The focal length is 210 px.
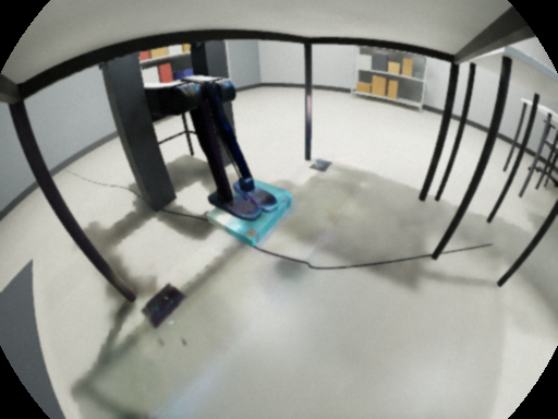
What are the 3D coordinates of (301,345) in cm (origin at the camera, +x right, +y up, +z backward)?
(6.0, -36.2, -49.0)

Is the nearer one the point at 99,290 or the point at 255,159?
the point at 99,290

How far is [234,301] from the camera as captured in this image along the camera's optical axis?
0.60m

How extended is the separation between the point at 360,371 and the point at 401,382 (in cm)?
12.6

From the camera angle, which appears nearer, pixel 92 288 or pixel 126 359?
pixel 126 359

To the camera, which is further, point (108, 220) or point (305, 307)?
point (108, 220)

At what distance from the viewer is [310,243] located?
2.540 ft

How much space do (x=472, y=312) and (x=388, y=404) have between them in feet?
1.42

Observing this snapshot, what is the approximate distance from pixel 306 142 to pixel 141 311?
1169 mm

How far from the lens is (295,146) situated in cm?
147.2

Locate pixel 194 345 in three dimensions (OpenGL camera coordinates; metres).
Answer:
(-0.238, -0.383, -0.487)

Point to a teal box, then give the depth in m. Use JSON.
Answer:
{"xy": [247, 228], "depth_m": 0.795}

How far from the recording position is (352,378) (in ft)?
1.32

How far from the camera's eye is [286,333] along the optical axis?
52.0cm

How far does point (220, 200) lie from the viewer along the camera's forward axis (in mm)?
875

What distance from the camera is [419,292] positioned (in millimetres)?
565

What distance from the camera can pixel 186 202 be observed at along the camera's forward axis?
39.97 inches

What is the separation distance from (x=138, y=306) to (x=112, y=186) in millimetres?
1107
